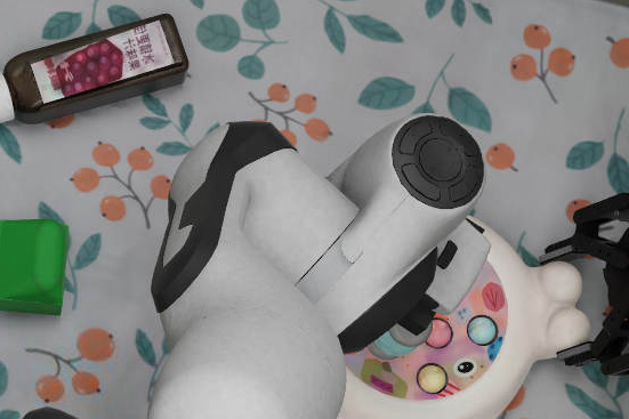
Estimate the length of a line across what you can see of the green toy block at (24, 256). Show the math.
Physical size ≈ 7.9 cm
Opposite edges: (20, 312), (28, 219)
Size in pixels = √((28 − 20)² + (312 − 219)²) = 93 px
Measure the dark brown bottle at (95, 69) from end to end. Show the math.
Physical size ≈ 14.6 cm
Opposite edges: (10, 94), (183, 45)
Size in pixels = √((183 − 10)² + (94 − 45)²) = 180 px
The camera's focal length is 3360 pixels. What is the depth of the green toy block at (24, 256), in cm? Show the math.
Distance = focal length × physical size / size in pixels = 3360 × 7.9 / 93 = 285.4 cm
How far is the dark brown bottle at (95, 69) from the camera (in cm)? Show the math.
Distance = focal length × physical size / size in pixels = 3360 × 14.6 / 180 = 272.5 cm
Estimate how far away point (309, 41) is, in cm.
278.7
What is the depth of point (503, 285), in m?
2.69
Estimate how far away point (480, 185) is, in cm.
229.8
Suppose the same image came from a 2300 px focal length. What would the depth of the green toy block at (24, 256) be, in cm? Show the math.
Distance = focal length × physical size / size in pixels = 2300 × 7.9 / 93 = 195.4 cm
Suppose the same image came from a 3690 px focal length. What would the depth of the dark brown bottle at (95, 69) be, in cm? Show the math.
Distance = focal length × physical size / size in pixels = 3690 × 14.6 / 180 = 299.3 cm
